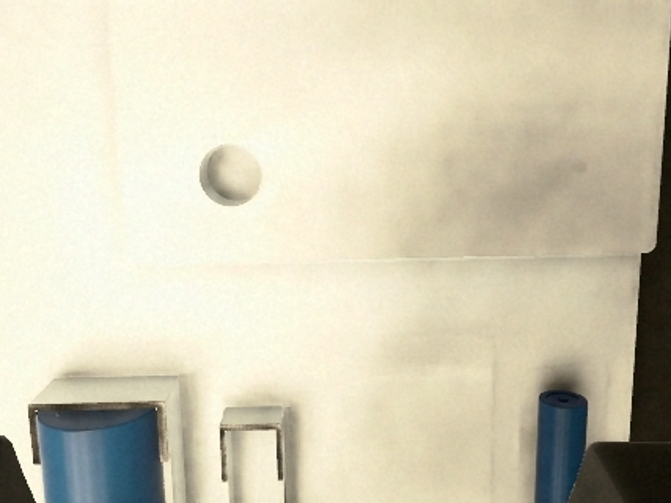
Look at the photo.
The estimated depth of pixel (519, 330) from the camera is two hundred nineteen millimetres.
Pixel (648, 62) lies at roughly one hundred ninety-two millimetres from the camera.
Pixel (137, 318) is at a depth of two hundred fifteen millimetres.
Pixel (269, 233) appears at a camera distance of one hundred ninety-seven millimetres.
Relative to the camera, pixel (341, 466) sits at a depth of two hundred twenty-six millimetres.
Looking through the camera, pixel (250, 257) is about one hundred ninety-eight millimetres away.
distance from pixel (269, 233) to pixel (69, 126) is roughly sixty-seven millimetres
